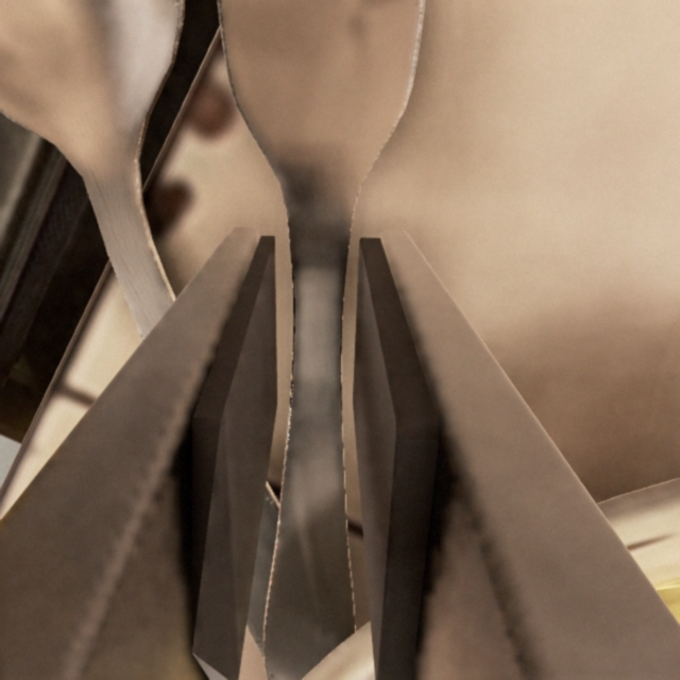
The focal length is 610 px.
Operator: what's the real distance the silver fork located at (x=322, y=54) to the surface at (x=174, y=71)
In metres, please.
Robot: Roughly 0.253 metres.
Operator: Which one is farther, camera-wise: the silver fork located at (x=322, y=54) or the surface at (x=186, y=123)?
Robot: The surface at (x=186, y=123).
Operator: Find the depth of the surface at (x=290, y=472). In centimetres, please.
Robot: Roughly 10.1 centimetres.
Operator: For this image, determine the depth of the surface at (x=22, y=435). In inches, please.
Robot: Roughly 14.7 inches.
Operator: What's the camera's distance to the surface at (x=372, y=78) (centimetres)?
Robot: Roughly 7.7 centimetres.
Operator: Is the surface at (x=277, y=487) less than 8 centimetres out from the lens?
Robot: No.
